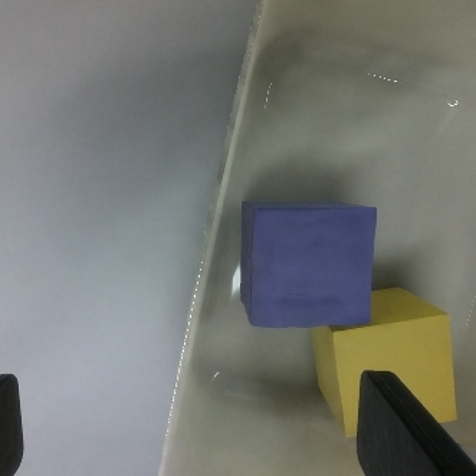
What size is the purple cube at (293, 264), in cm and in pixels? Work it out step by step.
Actual size ≈ 7.6 cm
Edges: (240, 264), (372, 264)
Size in the image = 372 − 240 = 132 px
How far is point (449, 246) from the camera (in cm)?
28.0
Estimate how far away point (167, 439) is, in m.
0.156
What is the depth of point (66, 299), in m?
0.284
